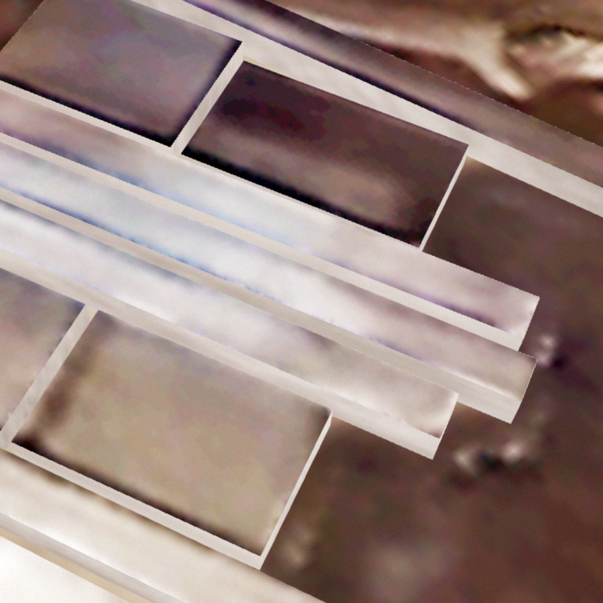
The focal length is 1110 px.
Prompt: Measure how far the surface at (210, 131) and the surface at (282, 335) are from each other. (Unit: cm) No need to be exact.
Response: 8 cm

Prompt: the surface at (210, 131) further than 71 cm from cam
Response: no

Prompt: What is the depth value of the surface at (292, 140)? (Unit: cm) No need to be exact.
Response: 37 cm

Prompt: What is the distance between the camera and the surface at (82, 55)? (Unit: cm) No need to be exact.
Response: 38 cm

